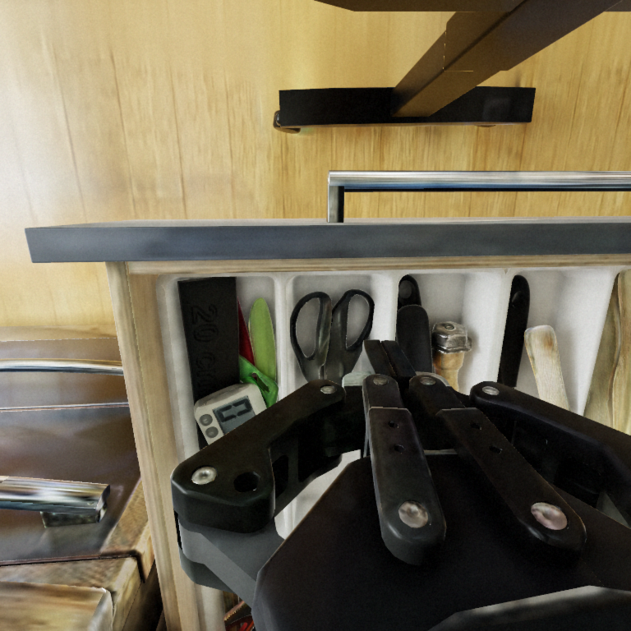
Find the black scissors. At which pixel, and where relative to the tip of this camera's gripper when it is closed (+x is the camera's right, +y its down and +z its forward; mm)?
(322, 361), offset (-23, 23, 170)

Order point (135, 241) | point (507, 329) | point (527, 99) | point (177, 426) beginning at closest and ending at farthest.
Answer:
point (135, 241)
point (177, 426)
point (507, 329)
point (527, 99)

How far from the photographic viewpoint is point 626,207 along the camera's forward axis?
1109 millimetres

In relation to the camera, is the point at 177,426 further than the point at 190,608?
No

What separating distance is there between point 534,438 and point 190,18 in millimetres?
1162

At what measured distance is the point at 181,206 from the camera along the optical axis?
3.338 feet

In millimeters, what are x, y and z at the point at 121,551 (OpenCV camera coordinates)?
(-185, 224, 345)

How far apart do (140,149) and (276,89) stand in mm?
396

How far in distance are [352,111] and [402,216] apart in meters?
0.343

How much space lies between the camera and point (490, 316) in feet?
1.039

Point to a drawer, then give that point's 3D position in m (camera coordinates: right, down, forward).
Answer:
(340, 237), at (0.015, -0.047, 0.219)

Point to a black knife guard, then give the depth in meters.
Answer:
(216, 354), 0.330 meters

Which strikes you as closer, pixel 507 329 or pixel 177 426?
pixel 177 426

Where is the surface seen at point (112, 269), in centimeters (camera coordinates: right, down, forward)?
(-13.4, -3.0, 24.0)

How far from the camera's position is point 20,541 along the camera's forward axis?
0.357 meters

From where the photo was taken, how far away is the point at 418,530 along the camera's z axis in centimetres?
6.3

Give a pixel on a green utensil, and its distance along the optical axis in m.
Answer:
(259, 323), 0.340 m

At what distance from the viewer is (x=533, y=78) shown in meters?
0.989

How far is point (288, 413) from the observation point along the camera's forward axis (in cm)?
10.3

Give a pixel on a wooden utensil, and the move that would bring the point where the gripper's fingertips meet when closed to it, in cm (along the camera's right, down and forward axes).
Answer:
[549, 369], offset (18.9, 3.0, 17.1)

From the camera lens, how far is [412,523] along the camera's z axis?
0.064m

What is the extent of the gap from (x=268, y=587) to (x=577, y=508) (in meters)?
0.066
